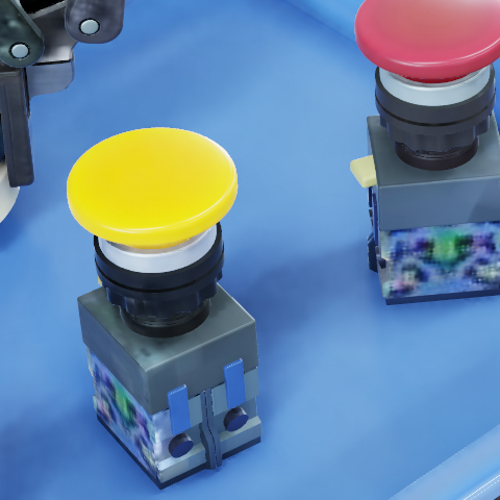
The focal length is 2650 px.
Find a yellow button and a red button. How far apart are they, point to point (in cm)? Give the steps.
Yellow button: pixel (183, 383), depth ≈ 60.1 cm
Red button: pixel (422, 241), depth ≈ 65.3 cm
Gap across the image ≈ 6.5 cm
Depth gap = 65.3 − 60.1 = 5.2 cm
Total distance = √(gap across the image² + depth gap²) = √(6.5² + 5.2²) = 8.3 cm
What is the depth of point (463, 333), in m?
0.66
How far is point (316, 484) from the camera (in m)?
0.62
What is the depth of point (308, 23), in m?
0.76
